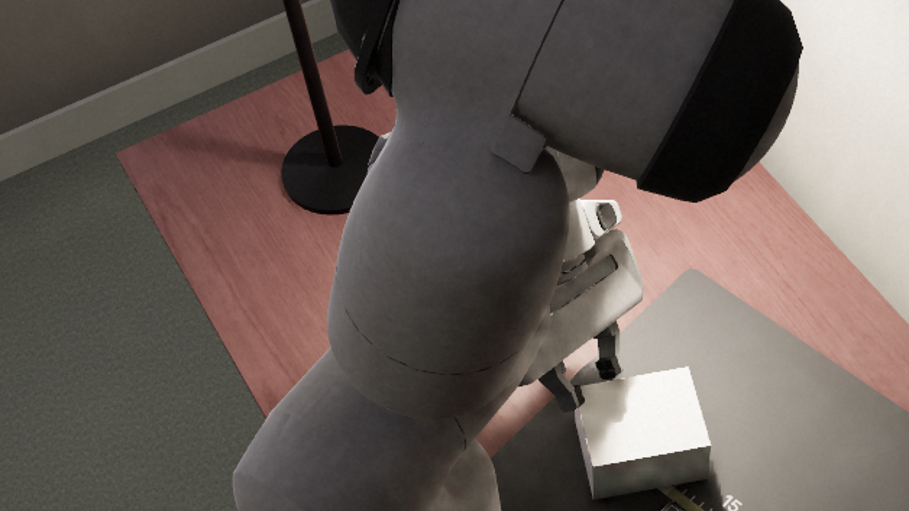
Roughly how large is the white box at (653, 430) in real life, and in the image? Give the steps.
Actual span ~ 11.4 cm
Edges: (580, 444), (704, 421)
Span in the image = sqrt((704 - 580)**2 + (444 - 421)**2) = 126 px
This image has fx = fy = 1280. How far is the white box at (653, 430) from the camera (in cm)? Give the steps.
Distance = focal length * actual span / span in the image = 1280 * 11.4 / 126 = 115.8 cm
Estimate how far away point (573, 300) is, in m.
1.07
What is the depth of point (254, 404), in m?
2.12
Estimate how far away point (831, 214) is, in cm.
133.8
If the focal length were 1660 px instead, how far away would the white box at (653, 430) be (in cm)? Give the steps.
Distance = focal length * actual span / span in the image = 1660 * 11.4 / 126 = 150.2 cm
